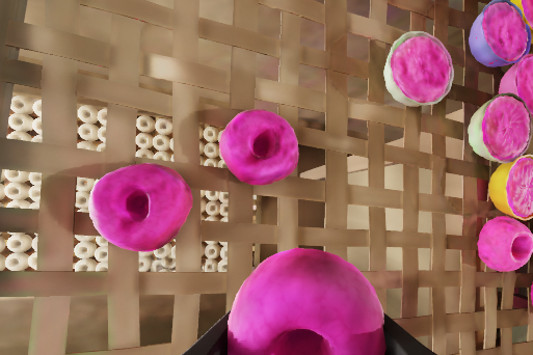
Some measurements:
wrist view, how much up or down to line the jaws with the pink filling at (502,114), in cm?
up by 8.3
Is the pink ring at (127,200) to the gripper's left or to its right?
left
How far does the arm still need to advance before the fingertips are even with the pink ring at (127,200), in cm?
6.9
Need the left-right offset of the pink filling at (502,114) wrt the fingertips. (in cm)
right by 19.0
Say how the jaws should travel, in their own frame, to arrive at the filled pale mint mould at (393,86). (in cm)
right by 8.0, up by 10.6, forward by 14.2
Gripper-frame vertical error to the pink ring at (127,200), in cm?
up by 2.9
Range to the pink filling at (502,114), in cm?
22.5
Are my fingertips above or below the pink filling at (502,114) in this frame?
below
